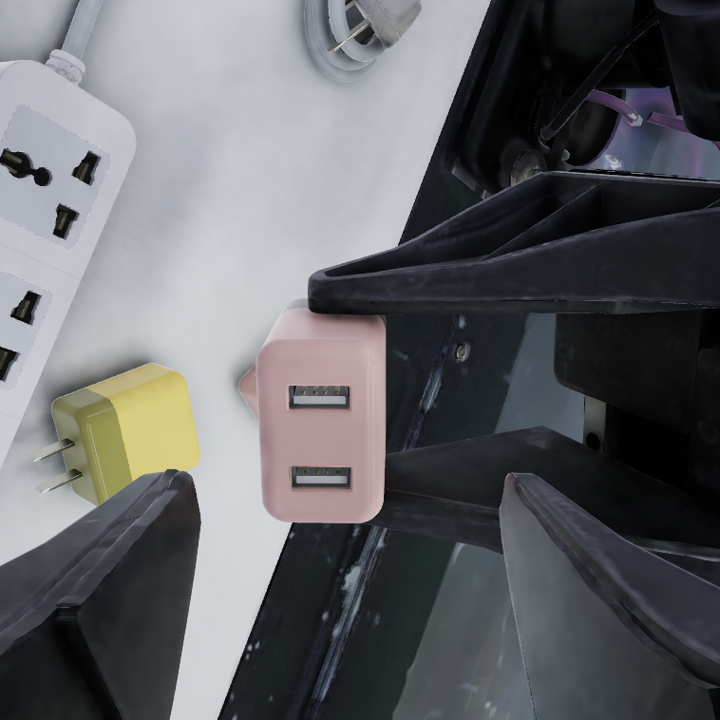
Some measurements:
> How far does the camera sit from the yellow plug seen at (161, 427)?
About 33.0 centimetres.
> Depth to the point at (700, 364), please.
About 20.5 centimetres.
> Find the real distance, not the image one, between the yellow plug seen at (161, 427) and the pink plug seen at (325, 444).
About 16.2 centimetres.
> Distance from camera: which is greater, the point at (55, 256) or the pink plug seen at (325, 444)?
The point at (55, 256).
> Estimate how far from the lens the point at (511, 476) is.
About 14.2 centimetres.
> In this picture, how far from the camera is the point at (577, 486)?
About 21.3 centimetres.
